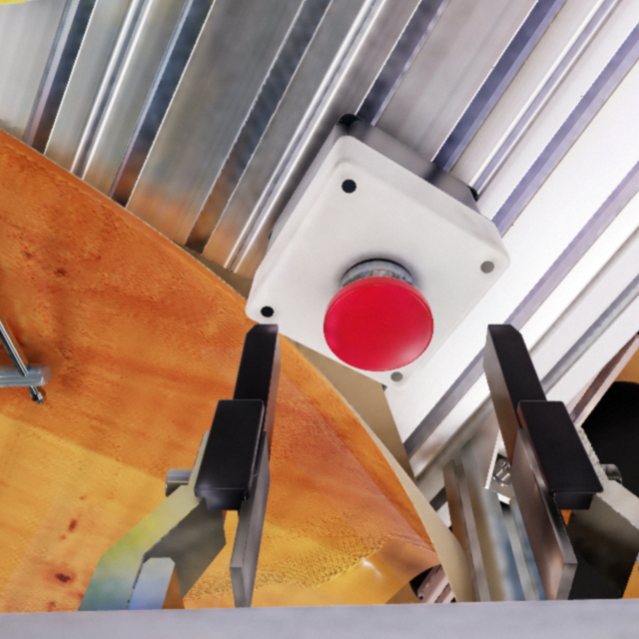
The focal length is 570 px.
The gripper's remaining advance to be level with the surface at <15, 459> is 10 centimetres.
The gripper's remaining advance to be level with the surface at <339, 521> is 10 centimetres.
The gripper's remaining advance to be level with the surface at <296, 523> is 10 centimetres.
For the fingers to line up with the surface at <339, 521>, the hand should shift 2 centimetres to the left.
The horizontal and vertical correction to target the surface at <15, 459> is 21 centimetres to the left and 16 centimetres down.
The surface at <296, 523> is positioned to the gripper's left.
